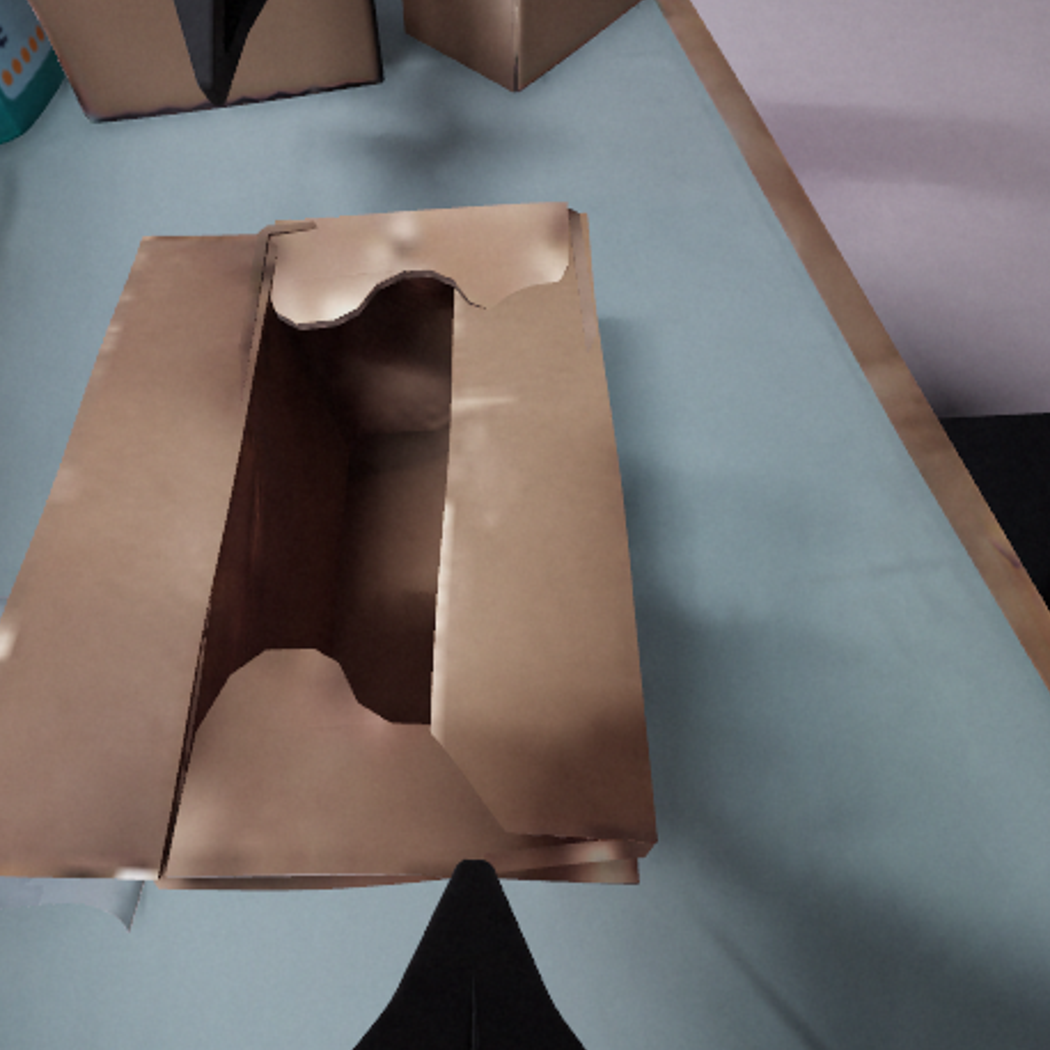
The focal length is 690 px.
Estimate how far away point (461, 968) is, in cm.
7.0
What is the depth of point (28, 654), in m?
0.175
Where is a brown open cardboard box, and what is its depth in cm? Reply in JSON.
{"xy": [379, 560], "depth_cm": 33.8}
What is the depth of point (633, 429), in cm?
38.1
